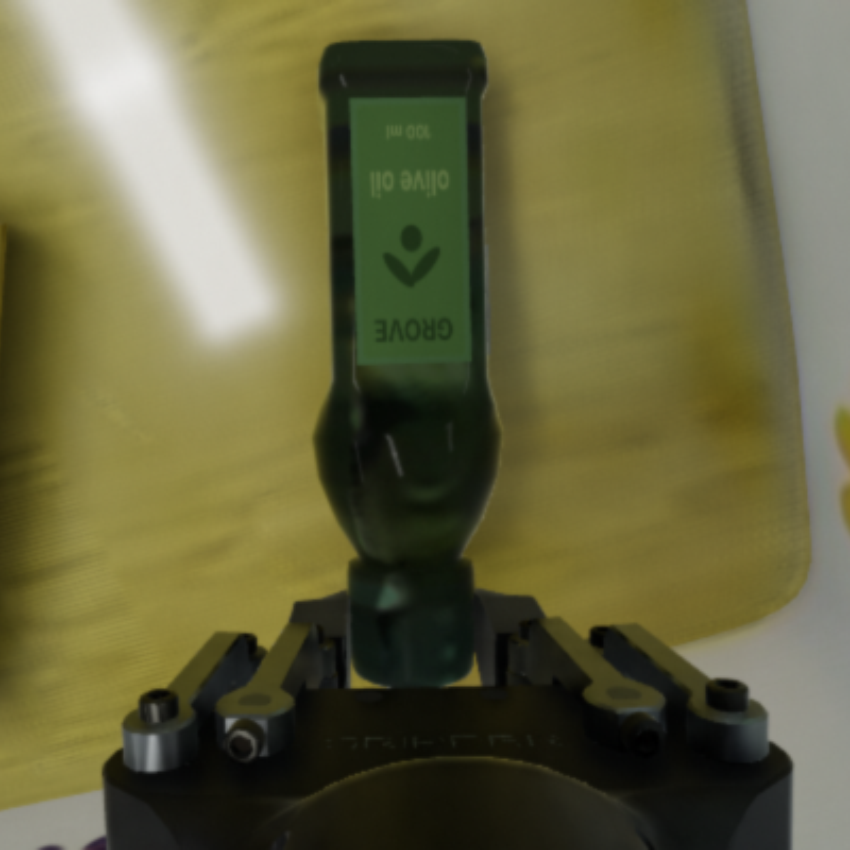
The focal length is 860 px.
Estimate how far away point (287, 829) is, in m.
0.09
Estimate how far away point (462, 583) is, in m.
0.20
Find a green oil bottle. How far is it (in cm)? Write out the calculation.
Position in the image: (404, 451)
Edges: (406, 40), (406, 568)
Apparent span = 568 - 40 = 528 px
Physical span ~ 11.9 cm
Distance = focal length * physical span / apparent span = 860 * 11.9 / 528 = 19.4 cm
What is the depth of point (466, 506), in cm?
19.8
